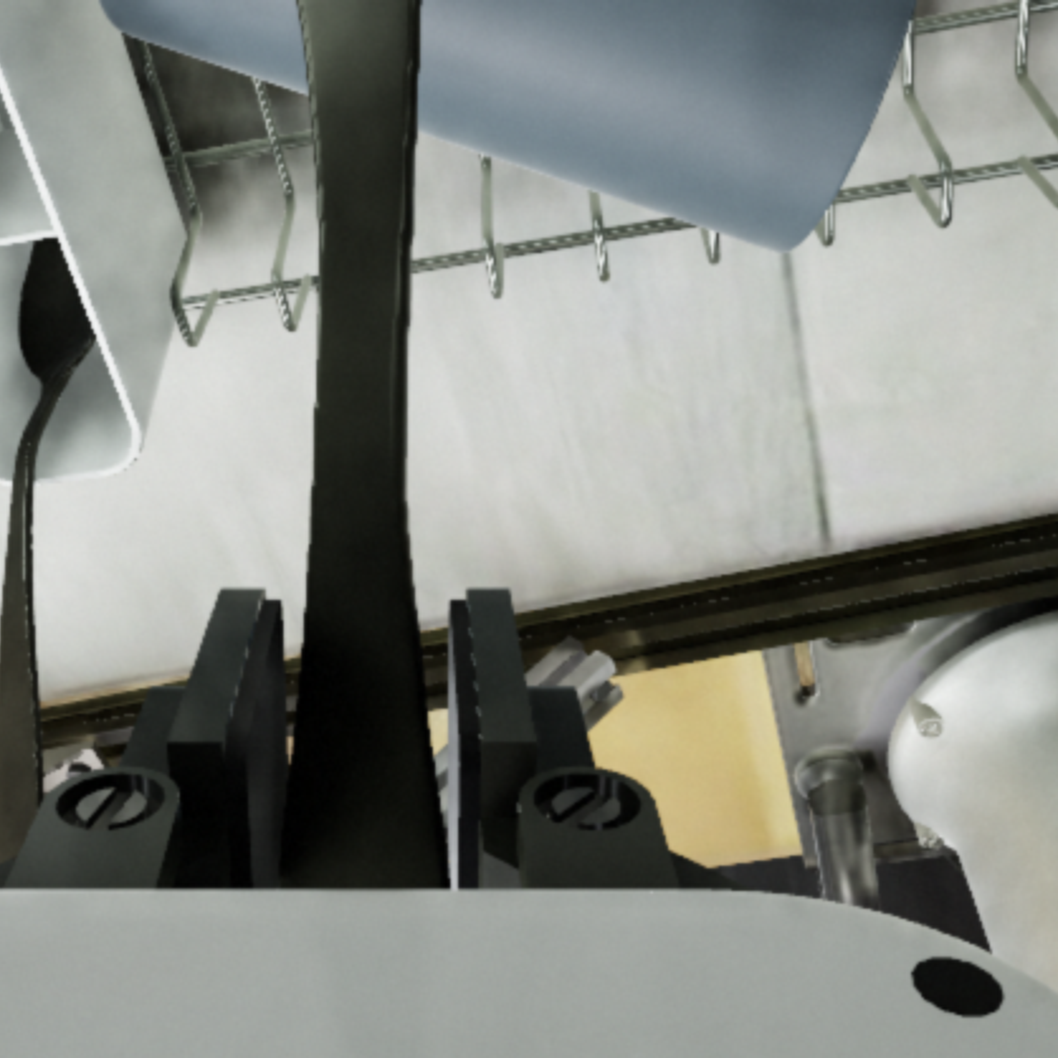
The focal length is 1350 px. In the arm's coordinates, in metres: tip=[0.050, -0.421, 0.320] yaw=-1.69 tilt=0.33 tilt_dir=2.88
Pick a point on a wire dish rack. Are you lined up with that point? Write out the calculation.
Wire dish rack: at (942, 21)
Spot straight below the gripper: (433, 55)
Offset right in the picture ≈ 0.119 m
Offset up in the picture ≈ 0.014 m
Picture right, in the arm's axes = (cos(yaw), sin(yaw)) = (cos(-1.69), sin(-1.69)) = (-0.119, -0.993)
Picture up, in the arm's axes = (-sin(yaw), cos(yaw)) = (0.993, -0.119)
Move = offset right * picture right + offset up * picture up = 0.119 * (-0.119, -0.993) + 0.014 * (0.993, -0.119) = (0.000, -0.120) m
Target = tip + move = (0.050, -0.421) + (0.000, -0.120) = (0.050, -0.541) m
Length of the move = sqrt(0.000^2 + (-0.120)^2) = 0.120 m
Lined up (within 0.02 m)? 0.120 >= 0.02, so no
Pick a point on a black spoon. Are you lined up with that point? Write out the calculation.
Black spoon: at (51, 335)
Spot straight below the gripper: (433, 55)
Offset right in the picture ≈ -0.092 m
Offset up in the picture ≈ -0.052 m
Picture right, in the arm's axes = (cos(yaw), sin(yaw)) = (cos(-1.69), sin(-1.69)) = (-0.119, -0.993)
Picture up, in the arm's axes = (-sin(yaw), cos(yaw)) = (0.993, -0.119)
Move = offset right * picture right + offset up * picture up = -0.092 * (-0.119, -0.993) + (-0.052) * (0.993, -0.119) = (-0.041, 0.098) m
Target = tip + move = (0.050, -0.421) + (-0.041, 0.098) = (0.009, -0.323) m
Length of the move = sqrt((-0.041)^2 + 0.098^2) = 0.106 m
Lined up (within 0.02 m)? 0.106 >= 0.02, so no
